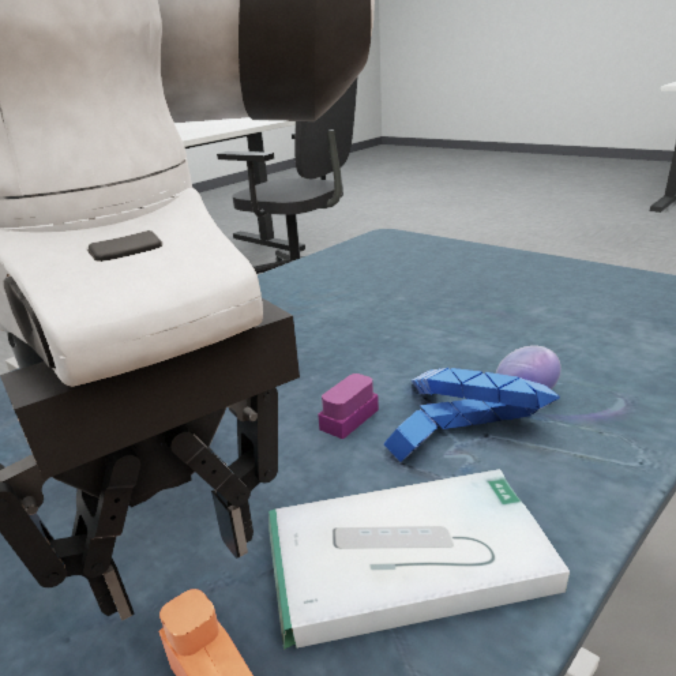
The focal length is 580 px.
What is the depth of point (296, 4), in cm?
22.5
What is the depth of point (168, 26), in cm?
22.7
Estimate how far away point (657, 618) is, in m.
1.213
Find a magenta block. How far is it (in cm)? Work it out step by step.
Pixel: (357, 393)
Opposite edges: (319, 428), (373, 383)
Size in pixels = sqrt((373 - 319)**2 + (428 - 383)**2) = 70 px
Actual size ~ 7.2 cm
Distance from the camera = focal length * actual size / size in pixels = 580 * 7.2 / 70 = 59.7 cm
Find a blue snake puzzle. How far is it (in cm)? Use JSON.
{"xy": [405, 440], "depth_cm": 51.8}
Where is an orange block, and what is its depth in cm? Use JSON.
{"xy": [207, 663], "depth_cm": 33.8}
